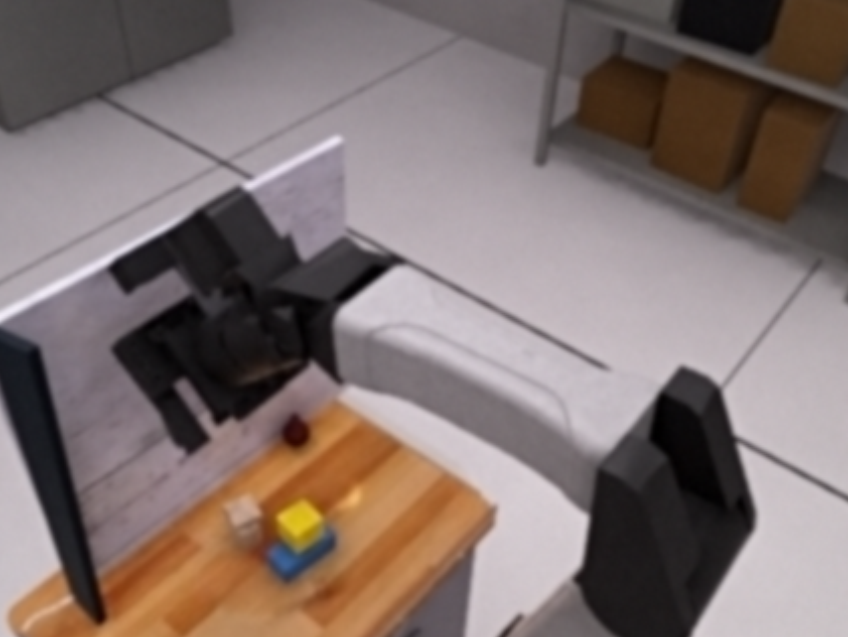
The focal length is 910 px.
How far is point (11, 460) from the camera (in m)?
1.915
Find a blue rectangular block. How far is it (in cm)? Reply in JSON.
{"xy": [280, 559], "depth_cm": 88.7}
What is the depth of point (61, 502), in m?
0.745
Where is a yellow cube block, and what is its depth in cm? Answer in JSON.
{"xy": [305, 527], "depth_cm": 87.8}
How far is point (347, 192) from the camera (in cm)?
269.9
